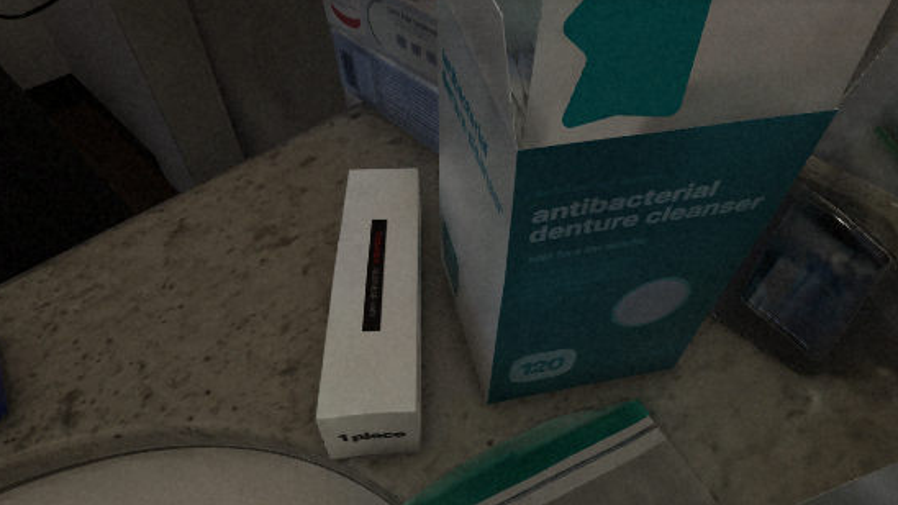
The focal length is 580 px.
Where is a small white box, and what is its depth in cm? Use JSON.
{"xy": [367, 376], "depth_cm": 24.9}
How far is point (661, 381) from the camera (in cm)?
29.7
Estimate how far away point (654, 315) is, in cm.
25.1
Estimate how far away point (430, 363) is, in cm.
30.2
